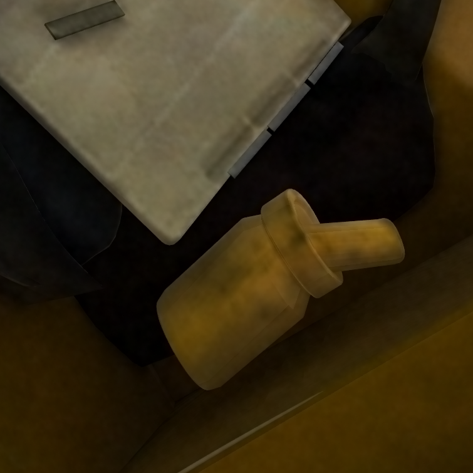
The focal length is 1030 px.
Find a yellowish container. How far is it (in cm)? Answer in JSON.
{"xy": [272, 273], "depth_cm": 67.2}
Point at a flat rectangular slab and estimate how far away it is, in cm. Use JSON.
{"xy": [170, 18], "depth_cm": 72.3}
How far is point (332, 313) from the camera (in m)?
0.83
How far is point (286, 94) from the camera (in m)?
0.75
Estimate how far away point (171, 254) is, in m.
0.76
